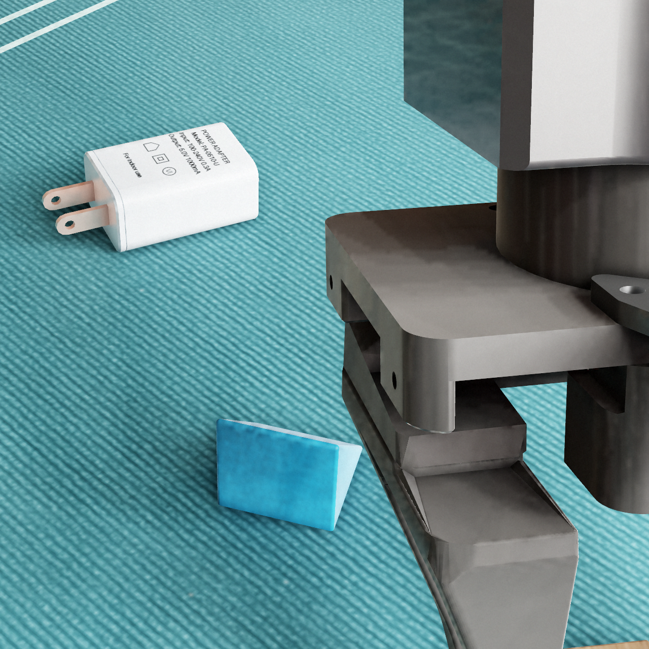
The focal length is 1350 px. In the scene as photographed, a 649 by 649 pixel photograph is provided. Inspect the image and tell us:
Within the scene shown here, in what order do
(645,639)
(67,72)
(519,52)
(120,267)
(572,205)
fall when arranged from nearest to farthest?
(519,52)
(572,205)
(645,639)
(120,267)
(67,72)

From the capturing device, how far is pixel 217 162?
1.259ft

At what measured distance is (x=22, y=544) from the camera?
29.9cm

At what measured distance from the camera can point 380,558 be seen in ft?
0.985

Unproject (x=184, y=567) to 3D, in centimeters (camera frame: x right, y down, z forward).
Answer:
(-3.1, 5.3, 29.6)

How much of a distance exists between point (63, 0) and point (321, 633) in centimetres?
29.4

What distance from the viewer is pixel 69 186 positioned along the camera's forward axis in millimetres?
384

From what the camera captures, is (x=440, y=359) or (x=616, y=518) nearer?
(x=440, y=359)

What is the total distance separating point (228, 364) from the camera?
34.7 cm

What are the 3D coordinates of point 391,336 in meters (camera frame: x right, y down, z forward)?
(0.009, 0.002, 0.183)

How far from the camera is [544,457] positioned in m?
0.326

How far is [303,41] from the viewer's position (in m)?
0.478

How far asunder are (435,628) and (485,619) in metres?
0.098

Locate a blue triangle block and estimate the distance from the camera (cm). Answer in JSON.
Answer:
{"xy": [297, 492], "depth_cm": 30.0}

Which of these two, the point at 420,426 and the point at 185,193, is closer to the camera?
the point at 420,426

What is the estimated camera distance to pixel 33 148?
41.9 cm

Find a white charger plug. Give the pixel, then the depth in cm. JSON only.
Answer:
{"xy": [225, 179], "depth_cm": 38.1}

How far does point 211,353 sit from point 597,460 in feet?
0.580

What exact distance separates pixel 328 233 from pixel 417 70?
0.031 metres
